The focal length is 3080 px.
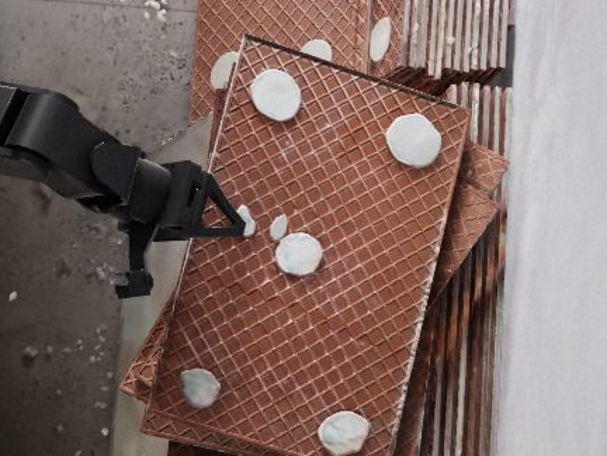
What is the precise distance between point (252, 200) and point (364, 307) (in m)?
0.154

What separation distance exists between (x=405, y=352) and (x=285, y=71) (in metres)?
0.304

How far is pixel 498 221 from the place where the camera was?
315.3 cm

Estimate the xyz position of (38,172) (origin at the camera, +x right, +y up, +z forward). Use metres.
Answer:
(-0.247, 0.052, 2.878)

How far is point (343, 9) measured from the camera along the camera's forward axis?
10.856ft

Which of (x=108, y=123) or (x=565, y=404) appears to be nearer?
(x=565, y=404)

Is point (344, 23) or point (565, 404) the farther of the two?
point (344, 23)

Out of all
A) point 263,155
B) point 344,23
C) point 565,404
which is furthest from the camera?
point 344,23

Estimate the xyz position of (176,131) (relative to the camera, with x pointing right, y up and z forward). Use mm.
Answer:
(-141, 107, 3414)

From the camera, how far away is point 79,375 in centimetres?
333.3

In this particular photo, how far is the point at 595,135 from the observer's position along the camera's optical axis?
2454 mm

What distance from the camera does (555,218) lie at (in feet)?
8.907

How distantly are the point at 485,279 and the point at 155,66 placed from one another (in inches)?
20.39

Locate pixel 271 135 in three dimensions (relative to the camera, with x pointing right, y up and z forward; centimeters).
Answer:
(-3.1, 9.1, 305.6)

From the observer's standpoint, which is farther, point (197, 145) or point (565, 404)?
point (197, 145)

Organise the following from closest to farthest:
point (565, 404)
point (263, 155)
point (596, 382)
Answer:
point (596, 382) → point (565, 404) → point (263, 155)

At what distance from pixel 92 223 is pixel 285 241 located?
40.7 centimetres

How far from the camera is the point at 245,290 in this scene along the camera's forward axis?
3.016m

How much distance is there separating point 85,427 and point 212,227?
425mm

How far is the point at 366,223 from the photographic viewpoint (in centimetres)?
306.9

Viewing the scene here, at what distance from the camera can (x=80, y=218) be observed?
3.381m

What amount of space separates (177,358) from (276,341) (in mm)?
102

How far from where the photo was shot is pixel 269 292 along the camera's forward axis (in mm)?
3023
